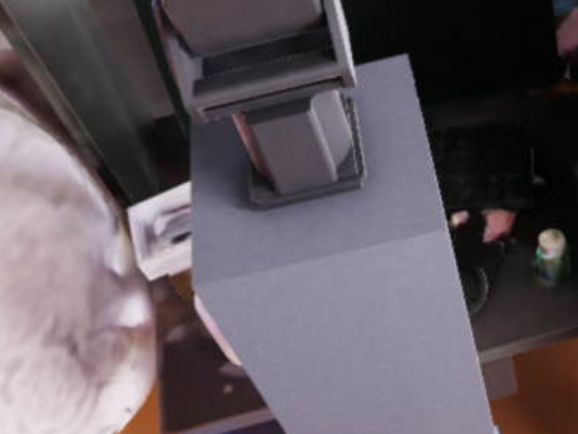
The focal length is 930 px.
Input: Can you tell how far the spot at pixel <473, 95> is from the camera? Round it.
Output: The spot at pixel <473, 95> is at a depth of 42 inches.
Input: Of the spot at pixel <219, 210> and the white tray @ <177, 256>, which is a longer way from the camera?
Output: Of the spot at pixel <219, 210> and the white tray @ <177, 256>, the more remote from the camera is the white tray @ <177, 256>.
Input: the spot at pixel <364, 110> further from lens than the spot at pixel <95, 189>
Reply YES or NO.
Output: NO.
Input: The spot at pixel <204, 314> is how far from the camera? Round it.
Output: The range from the camera to the spot at pixel <204, 314> is 39 inches.
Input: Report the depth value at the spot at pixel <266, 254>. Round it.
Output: Looking through the camera, the spot at pixel <266, 254> is about 20 inches away.
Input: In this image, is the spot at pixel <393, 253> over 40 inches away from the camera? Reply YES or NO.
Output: NO.
